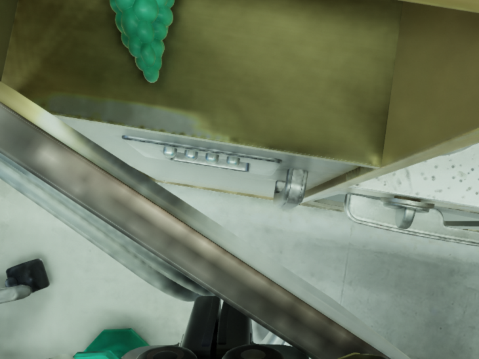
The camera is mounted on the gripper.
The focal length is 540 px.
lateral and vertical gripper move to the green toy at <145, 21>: 5.7cm to the left; 11.8cm up
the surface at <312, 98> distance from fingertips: 24.4cm
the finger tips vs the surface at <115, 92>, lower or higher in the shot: lower
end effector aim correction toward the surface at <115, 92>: 8.3cm to the left; 7.7cm up
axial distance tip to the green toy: 19.9cm
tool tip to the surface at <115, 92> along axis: 22.4cm
